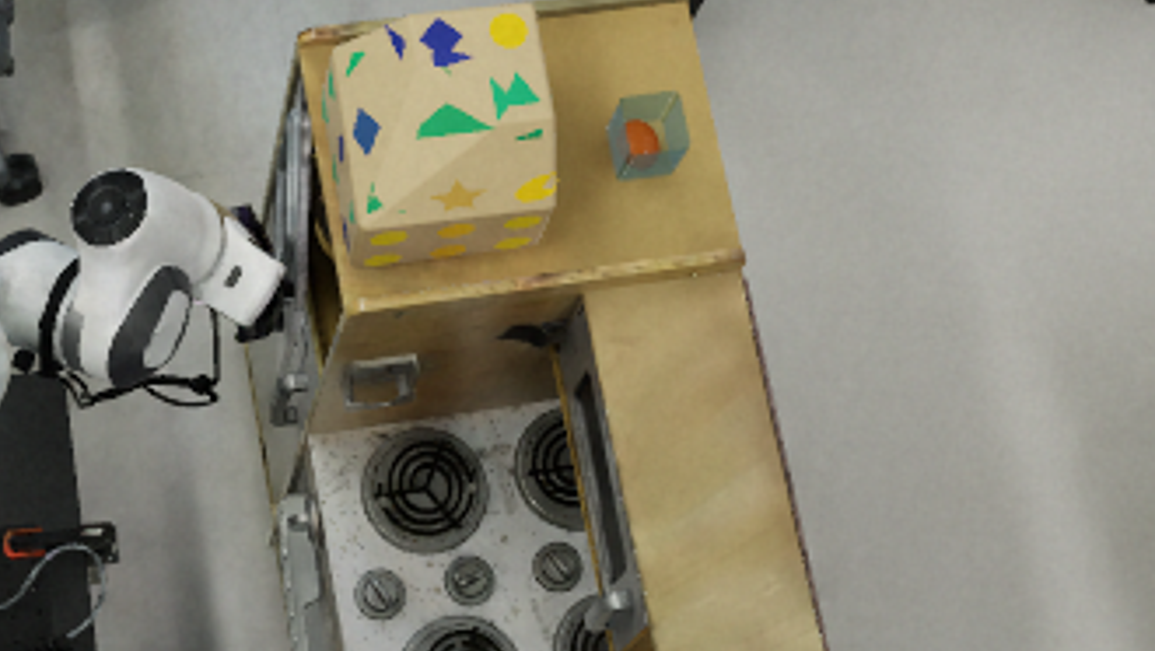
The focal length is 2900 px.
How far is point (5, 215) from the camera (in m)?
3.695
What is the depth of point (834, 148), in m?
3.885
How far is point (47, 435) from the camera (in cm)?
288.9
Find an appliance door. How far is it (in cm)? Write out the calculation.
Position in the image: (288, 246)
Edge pixels: (287, 366), (294, 94)
Span in the image = sqrt((294 - 287)**2 + (366 - 94)**2) = 272 px
True span ~ 26.6 cm
Distance = focal length * true span / span in the image = 2900 * 26.6 / 272 = 283.6 cm
